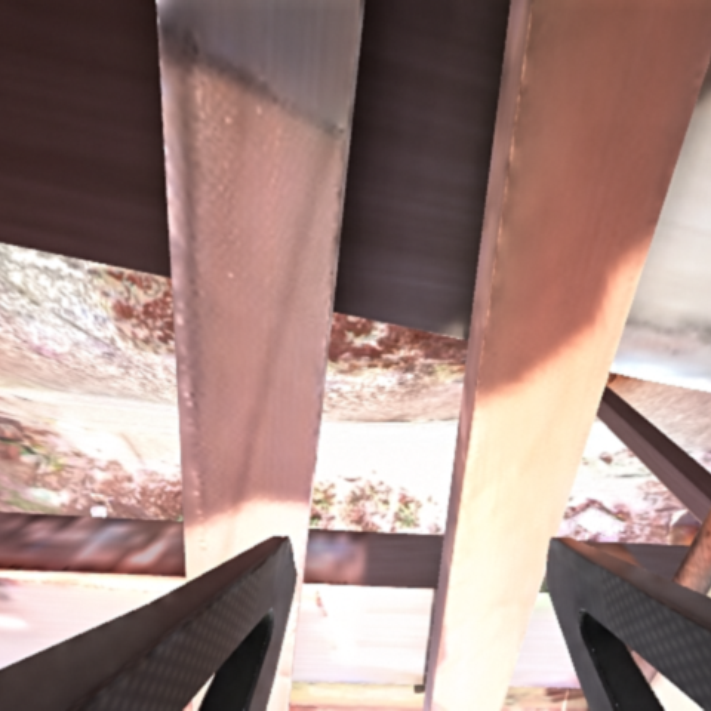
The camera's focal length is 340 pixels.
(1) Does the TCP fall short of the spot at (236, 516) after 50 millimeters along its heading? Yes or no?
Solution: No
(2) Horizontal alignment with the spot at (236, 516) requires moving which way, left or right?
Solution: Left, judging by the image.
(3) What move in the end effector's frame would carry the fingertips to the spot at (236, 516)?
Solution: Shift 63 millimeters left, 13 millimeters down and 39 millimeters forward.
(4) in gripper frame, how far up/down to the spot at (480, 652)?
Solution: It's 100 millimeters down.
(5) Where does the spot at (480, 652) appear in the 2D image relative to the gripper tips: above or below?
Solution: In the 2D image, the spot at (480, 652) is below the gripper tips.
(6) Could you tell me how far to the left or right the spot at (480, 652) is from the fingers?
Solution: That's 34 millimeters right.
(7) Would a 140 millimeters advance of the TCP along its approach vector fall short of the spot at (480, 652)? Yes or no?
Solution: No
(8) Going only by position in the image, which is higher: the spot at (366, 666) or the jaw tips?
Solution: In the image, the jaw tips appear higher than the spot at (366, 666).
